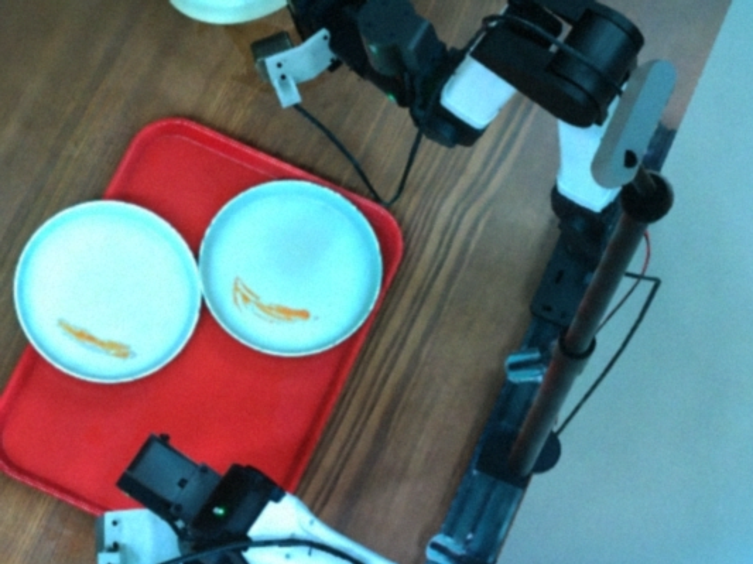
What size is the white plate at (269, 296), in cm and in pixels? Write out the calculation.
True size ≈ 18.3 cm
Opposite edges: (199, 268), (381, 268)
Size in the image = 381 - 199 = 182 px
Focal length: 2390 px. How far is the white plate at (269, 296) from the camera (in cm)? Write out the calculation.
Depth = focal length * true size / size in the image = 2390 * 18.3 / 182 = 240.3 cm
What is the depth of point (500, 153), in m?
2.49
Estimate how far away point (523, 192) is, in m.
2.48
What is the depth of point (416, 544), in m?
2.36
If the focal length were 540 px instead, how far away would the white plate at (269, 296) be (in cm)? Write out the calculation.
Depth = focal length * true size / size in the image = 540 * 18.3 / 182 = 54.3 cm
